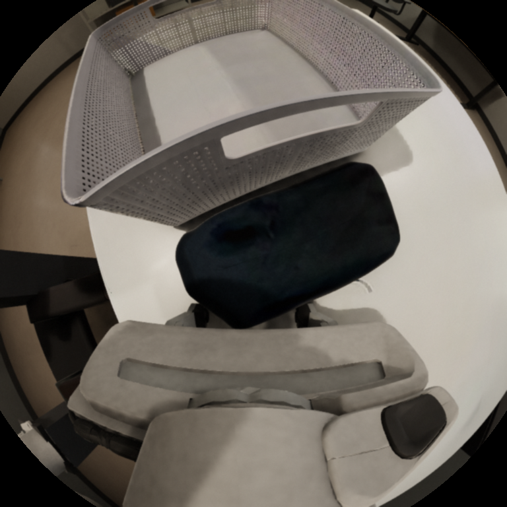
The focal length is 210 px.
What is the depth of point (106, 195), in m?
0.083
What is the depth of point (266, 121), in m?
0.085
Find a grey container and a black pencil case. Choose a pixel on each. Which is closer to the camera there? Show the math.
Grey container: at (264, 126), depth ≈ 19.6 cm
Black pencil case: at (226, 262), depth ≈ 13.4 cm
Comparison: 13.4 < 19.6
Closer to the camera: black pencil case
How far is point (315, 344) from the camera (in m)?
0.108
